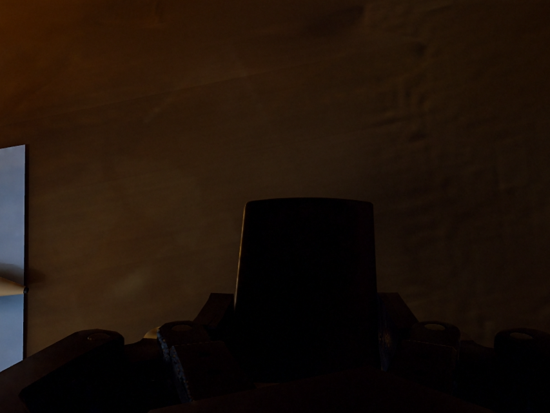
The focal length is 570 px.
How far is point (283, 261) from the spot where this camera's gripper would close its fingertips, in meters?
0.020

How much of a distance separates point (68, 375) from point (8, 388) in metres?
0.013

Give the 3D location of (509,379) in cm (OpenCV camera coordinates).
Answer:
(5.3, 3.9, 12.8)

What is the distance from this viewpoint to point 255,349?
6.83 inches

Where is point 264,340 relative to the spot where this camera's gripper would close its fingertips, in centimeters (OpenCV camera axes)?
(-1.3, 0.4, -1.3)

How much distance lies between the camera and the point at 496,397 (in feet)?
0.433

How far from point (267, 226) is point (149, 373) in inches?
2.98

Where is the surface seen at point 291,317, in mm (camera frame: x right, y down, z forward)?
(5, 35, 177)

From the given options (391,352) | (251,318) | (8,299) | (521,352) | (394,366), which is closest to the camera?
(394,366)

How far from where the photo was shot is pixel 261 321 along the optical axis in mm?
178

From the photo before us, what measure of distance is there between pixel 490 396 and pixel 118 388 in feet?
0.285

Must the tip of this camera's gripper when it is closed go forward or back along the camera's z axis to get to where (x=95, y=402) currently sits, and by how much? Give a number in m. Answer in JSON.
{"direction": "back", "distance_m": 0.055}

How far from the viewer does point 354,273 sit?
0.185m

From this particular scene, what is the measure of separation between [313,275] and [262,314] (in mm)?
21

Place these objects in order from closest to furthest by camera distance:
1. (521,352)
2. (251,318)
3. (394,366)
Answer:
(394,366) < (521,352) < (251,318)

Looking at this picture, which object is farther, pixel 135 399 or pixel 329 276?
pixel 329 276

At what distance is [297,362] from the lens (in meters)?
0.169

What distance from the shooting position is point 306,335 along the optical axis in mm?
174

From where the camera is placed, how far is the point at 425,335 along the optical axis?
133 mm

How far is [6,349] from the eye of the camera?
0.247 metres

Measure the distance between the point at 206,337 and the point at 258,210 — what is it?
7.5 centimetres

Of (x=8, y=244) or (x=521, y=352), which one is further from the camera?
(x=8, y=244)

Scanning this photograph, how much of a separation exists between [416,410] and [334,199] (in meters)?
0.153

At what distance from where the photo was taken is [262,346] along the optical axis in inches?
6.83

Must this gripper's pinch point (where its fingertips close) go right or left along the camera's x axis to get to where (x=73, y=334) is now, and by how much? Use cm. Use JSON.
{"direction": "left", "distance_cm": 5.7}

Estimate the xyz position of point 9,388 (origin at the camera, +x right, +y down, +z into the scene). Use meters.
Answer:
(-0.049, 0.033, 0.106)

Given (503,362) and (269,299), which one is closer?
(503,362)
